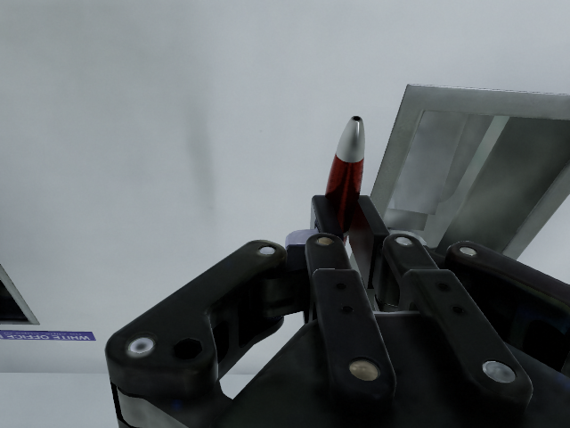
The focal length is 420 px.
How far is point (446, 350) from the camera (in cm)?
8.7
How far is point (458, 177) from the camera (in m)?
0.58
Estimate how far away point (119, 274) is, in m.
0.41
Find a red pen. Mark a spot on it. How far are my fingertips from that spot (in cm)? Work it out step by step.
Where the fingertips would meet: at (337, 216), depth ≈ 17.7 cm
Red pen: at (347, 165), depth ≈ 15.0 cm
Ahead = object depth - fingertip depth = 15.0 - 17.7 = -2.7 cm
Right of the fingertips ≈ 0.0 cm
Down from the fingertips ≈ -1.8 cm
Distance = sqrt(ahead^2 + right^2 + down^2) = sqrt((-2.7)^2 + 0.0^2 + (-1.8)^2) = 3.2 cm
